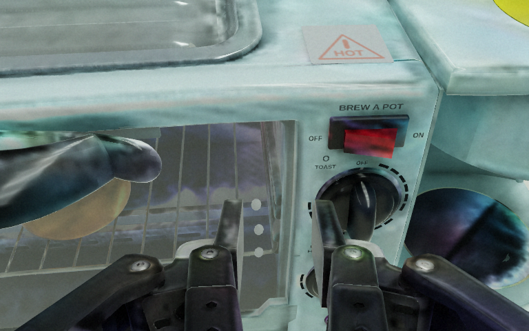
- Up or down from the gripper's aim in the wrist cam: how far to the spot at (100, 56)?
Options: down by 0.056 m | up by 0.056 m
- up by 0.056 m
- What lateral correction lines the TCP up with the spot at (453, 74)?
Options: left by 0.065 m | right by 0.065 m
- right by 0.065 m
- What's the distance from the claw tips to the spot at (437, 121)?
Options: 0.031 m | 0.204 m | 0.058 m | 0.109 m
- 0.109 m
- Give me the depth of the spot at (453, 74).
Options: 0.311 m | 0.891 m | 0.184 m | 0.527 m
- 0.184 m
